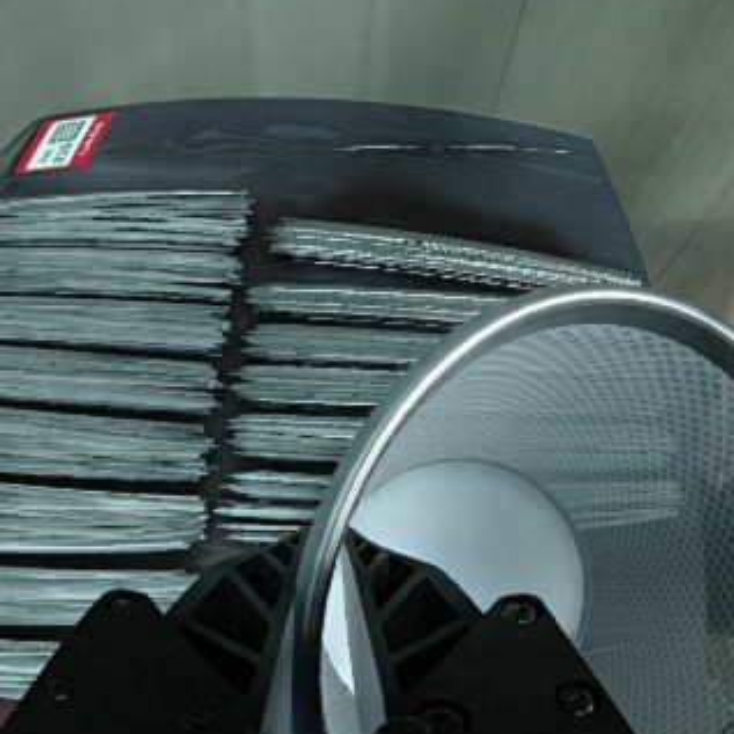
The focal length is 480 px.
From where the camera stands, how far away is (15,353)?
0.307 metres

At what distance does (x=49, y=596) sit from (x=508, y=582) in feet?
0.915

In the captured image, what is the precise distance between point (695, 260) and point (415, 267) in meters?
0.631

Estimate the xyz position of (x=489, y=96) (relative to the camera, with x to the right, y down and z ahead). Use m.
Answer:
(0.144, -0.309, 0.482)

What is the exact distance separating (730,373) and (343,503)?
115 mm

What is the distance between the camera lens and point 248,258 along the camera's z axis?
0.381 meters

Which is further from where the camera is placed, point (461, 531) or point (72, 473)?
point (72, 473)

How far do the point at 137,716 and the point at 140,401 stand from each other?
0.994 feet

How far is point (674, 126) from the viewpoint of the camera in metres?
0.478

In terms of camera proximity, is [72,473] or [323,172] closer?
[72,473]

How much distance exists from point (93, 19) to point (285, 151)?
27.5 centimetres

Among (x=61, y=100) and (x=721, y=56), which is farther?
(x=61, y=100)

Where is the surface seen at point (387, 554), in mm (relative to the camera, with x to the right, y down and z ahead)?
(4, 37, 90)

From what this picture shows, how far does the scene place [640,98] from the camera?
1.489 ft

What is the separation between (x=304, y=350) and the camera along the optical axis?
0.330 meters

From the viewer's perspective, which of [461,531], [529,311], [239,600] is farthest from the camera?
[461,531]

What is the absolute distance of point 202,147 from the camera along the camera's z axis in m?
0.439

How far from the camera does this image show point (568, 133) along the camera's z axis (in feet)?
1.693

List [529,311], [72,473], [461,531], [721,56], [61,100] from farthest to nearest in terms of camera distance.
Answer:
[61,100]
[721,56]
[72,473]
[461,531]
[529,311]

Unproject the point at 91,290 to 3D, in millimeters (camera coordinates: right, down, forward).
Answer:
(-227, -65, 351)

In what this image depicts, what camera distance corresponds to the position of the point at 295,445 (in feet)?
0.986

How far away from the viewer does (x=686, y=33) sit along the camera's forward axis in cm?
36.4

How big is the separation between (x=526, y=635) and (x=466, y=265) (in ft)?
1.164
